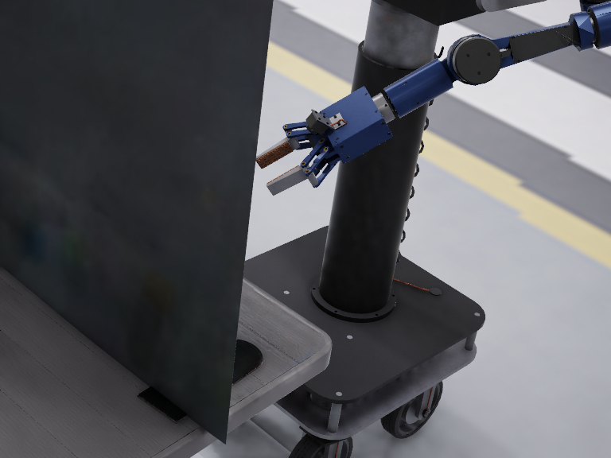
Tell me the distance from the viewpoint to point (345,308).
2.50 meters
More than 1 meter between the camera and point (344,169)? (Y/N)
Y
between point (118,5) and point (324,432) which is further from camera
point (324,432)
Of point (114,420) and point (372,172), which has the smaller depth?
point (114,420)
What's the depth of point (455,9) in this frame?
2.07 meters
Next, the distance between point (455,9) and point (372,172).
0.40 meters
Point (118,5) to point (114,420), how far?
0.59 meters
